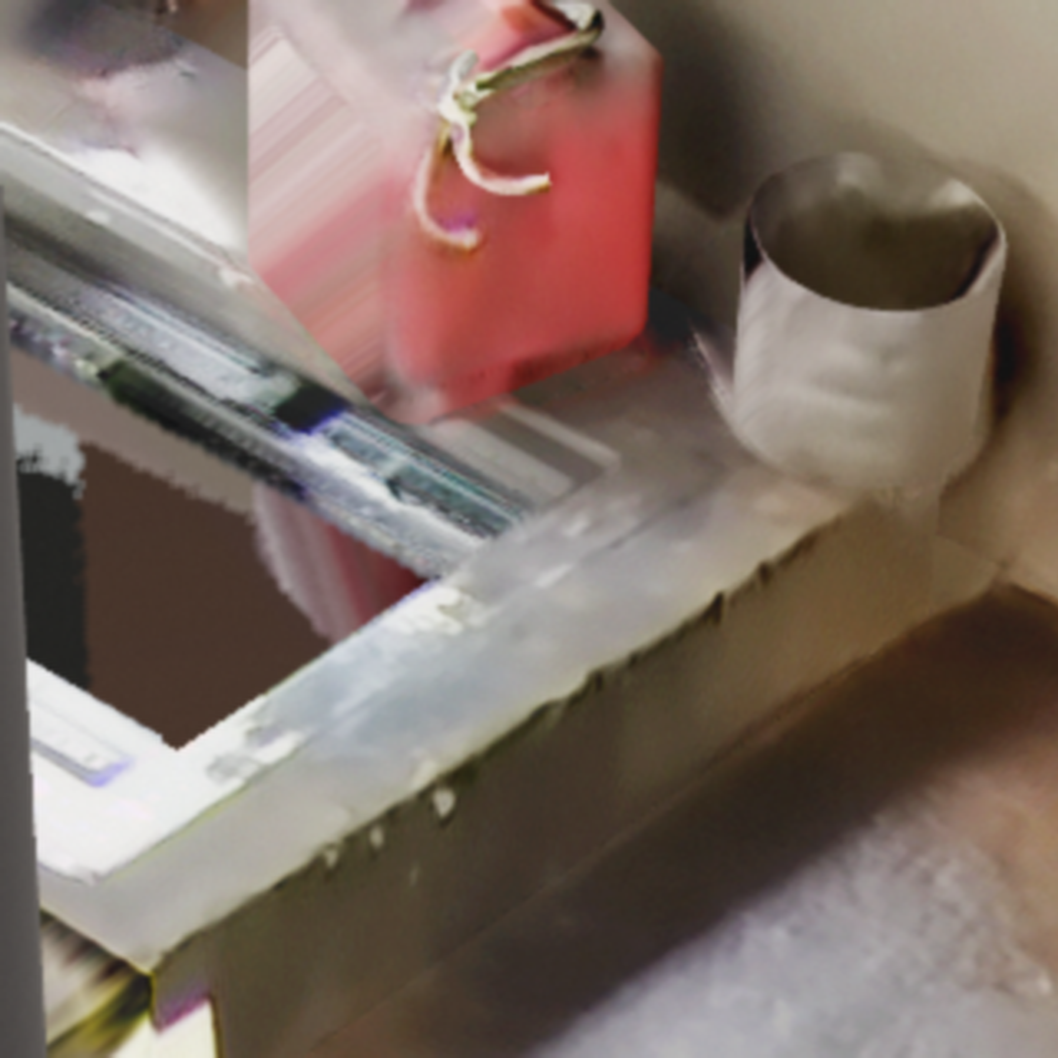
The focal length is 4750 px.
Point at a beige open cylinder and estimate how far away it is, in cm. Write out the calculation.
Position in the image: (848, 295)
Edge pixels: (847, 485), (884, 156)
Size in the image = √((884 − 847)² + (485 − 156)²) = 331 px
Physical size ≈ 21.2 cm
Depth = focal length × physical size / size in the image = 4750 × 21.2 / 331 = 304.2 cm
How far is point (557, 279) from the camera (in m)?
2.894
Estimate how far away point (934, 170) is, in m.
2.926
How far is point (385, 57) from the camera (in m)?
2.832
